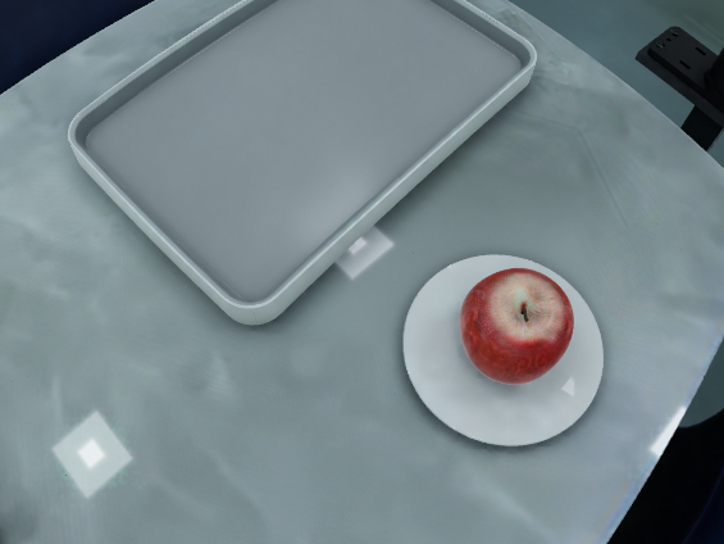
farther one between pixel column 350, row 502 and the grey tray @ column 232, row 119	The grey tray @ column 232, row 119.
the red apple @ column 537, row 325 range from camera	438 millimeters.
camera range gap pixel column 460, row 67 over pixel column 288, row 367	128 millimeters.
3D dist the red apple @ column 537, row 325 to the grey tray @ column 232, row 119	327 millimeters.
